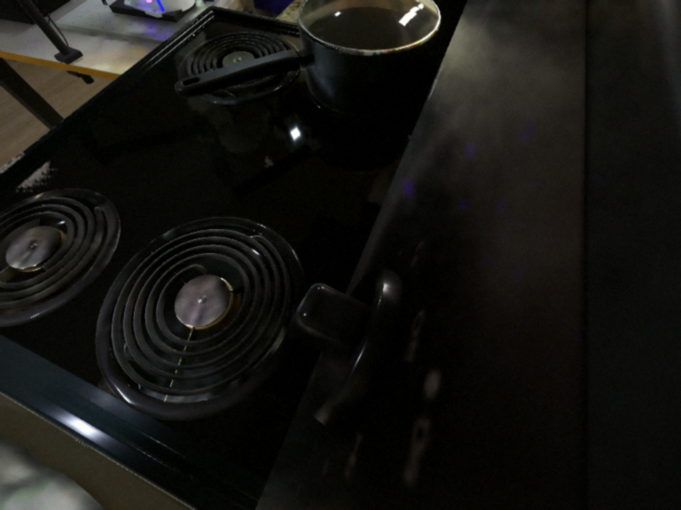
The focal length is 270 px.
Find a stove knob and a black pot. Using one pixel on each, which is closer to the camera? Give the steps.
Stove knob: pixel (372, 333), depth ≈ 6.2 cm
Black pot: pixel (347, 82), depth ≈ 39.2 cm
Depths: 6.2 < 39.2
Closer: stove knob
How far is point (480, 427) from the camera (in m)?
0.030
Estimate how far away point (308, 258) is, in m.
0.338
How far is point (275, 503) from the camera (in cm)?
9.1
